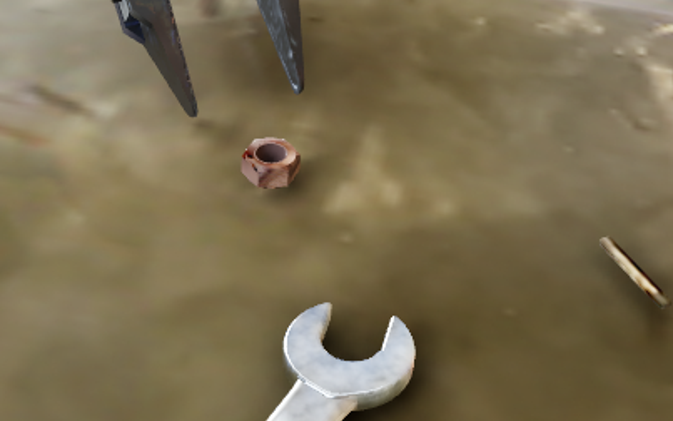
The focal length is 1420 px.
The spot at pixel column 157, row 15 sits 43.5 centimeters from the camera.
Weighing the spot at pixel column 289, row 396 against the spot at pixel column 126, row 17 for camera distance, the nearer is the spot at pixel column 289, row 396.
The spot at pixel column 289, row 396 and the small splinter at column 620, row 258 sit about 11.6 centimeters from each other.
